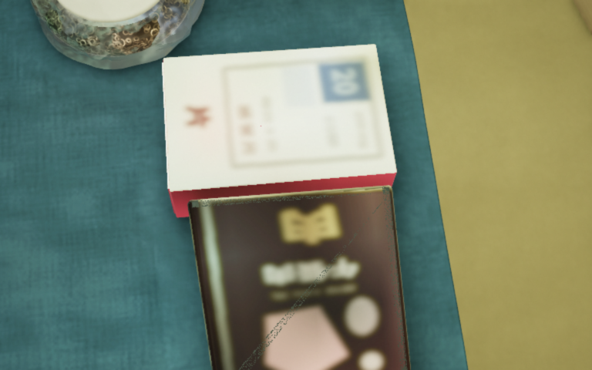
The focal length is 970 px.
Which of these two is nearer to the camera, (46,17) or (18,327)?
(18,327)

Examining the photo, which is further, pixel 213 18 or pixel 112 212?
pixel 213 18

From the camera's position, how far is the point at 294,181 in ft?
1.459

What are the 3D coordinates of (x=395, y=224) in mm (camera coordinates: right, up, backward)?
(44, -18, -432)

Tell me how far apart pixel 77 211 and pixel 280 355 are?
13.5cm

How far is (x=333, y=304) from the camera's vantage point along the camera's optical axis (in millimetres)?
415

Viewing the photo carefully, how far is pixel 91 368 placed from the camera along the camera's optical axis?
447 millimetres

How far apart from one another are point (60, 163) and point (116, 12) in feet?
0.262

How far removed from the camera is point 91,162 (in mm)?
484

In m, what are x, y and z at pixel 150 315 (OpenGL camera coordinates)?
(-0.068, -0.061, -0.457)

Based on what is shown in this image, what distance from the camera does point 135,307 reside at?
458 millimetres

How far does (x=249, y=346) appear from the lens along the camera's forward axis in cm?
40.8

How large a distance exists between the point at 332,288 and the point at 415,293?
0.208ft

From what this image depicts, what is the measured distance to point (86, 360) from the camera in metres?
0.449

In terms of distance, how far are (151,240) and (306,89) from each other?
0.104 metres

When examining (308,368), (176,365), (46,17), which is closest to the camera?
(308,368)

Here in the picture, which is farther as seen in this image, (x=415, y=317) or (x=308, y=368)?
(x=415, y=317)

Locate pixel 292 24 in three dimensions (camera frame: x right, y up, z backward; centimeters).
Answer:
(-0.2, 8.5, -51.6)

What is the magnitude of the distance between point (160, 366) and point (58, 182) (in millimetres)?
106

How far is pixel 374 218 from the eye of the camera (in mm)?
430

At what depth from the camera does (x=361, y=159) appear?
1.473 ft

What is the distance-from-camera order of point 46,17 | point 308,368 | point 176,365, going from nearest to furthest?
point 308,368 → point 176,365 → point 46,17

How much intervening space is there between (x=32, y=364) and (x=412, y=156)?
20.9 cm
